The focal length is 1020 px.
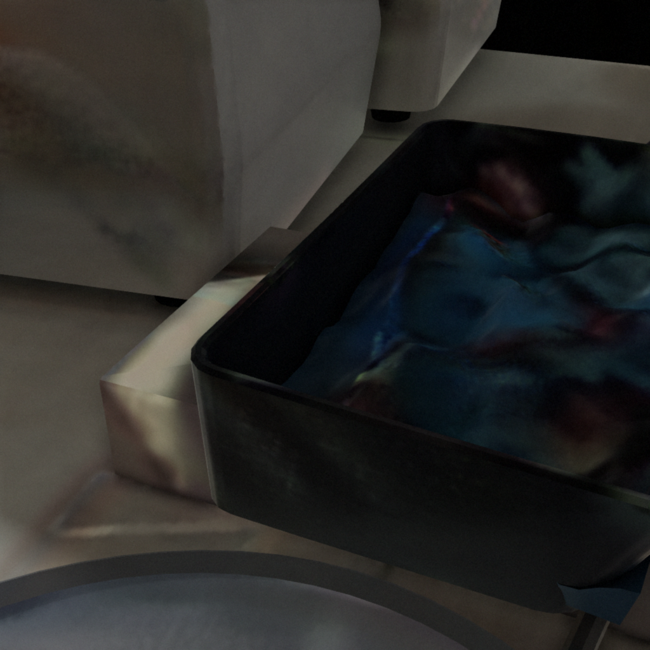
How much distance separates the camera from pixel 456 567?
191 mm

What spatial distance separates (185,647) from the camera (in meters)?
0.150

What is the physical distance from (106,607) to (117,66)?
0.198m

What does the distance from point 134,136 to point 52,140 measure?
0.098ft

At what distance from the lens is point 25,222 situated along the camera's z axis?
346 mm

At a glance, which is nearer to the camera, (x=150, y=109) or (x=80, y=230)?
(x=150, y=109)

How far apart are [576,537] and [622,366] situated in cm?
6.7

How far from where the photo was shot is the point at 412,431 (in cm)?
16.8

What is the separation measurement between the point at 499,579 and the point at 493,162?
0.130 metres

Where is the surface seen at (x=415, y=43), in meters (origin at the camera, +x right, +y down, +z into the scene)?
(0.043, -0.133, 0.480)

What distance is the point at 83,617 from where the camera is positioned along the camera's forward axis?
154 millimetres

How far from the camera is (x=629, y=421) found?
0.681 ft

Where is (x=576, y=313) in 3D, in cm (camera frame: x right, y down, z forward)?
(5.9, -0.3, 23.8)

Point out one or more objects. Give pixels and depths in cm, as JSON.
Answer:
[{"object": "black basket", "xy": [457, 517], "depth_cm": 17.6}]

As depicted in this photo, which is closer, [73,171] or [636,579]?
[636,579]

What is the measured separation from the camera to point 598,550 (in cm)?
16.5

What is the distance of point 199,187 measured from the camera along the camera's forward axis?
31.6 centimetres

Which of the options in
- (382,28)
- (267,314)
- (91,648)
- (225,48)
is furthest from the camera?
(382,28)
